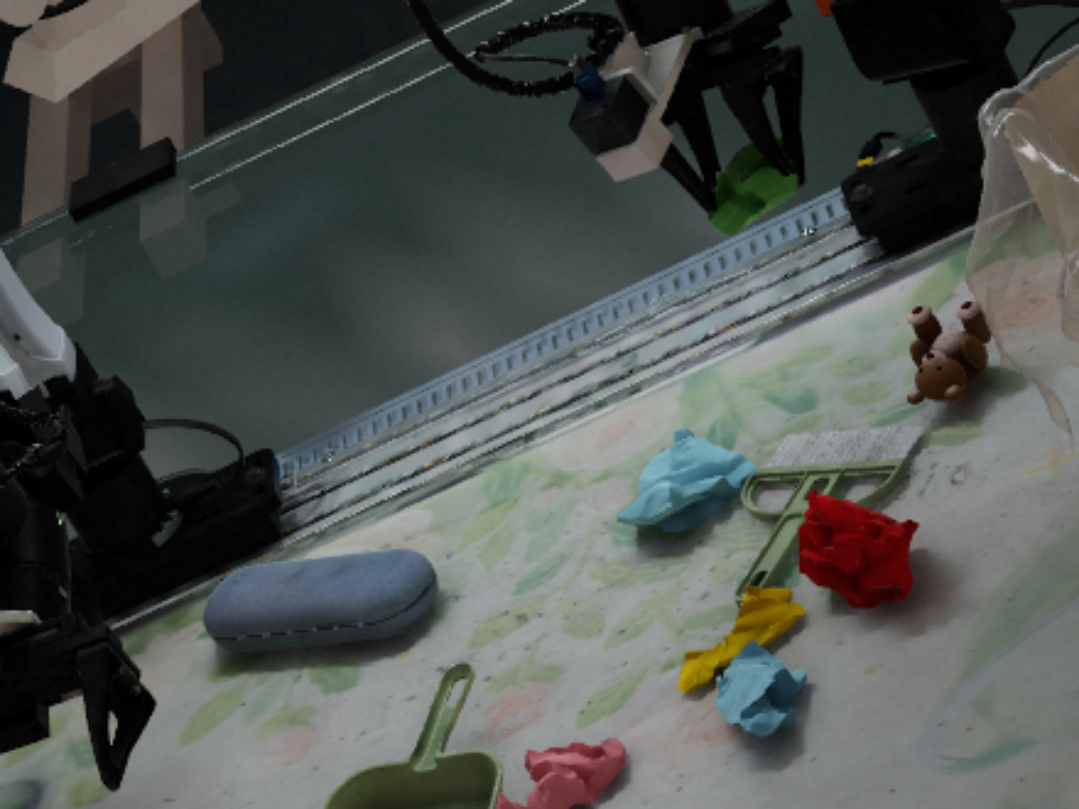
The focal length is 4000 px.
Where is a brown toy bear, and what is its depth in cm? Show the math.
Pixel: (962, 351)
Endpoints: (910, 351), (988, 351)
Span in pixels = 988 - 910 = 78 px
Physical span ≈ 4.7 cm
Distance from the camera = focal length · physical span / span in pixels = 4000 · 4.7 / 78 = 241.0 cm
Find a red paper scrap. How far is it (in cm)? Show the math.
Pixel: (866, 555)
Endpoints: (842, 595), (870, 510)
Span in pixels = √((870 - 842)² + (595 - 510)²) = 89 px
Physical span ≈ 4.9 cm
Distance from the camera = focal length · physical span / span in pixels = 4000 · 4.9 / 89 = 220.2 cm
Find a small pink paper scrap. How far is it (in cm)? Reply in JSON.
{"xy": [584, 763], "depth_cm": 217.1}
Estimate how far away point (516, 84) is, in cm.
213.1
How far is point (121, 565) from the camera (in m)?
2.583
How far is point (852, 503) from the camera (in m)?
2.208
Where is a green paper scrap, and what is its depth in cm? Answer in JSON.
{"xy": [763, 189], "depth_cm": 218.0}
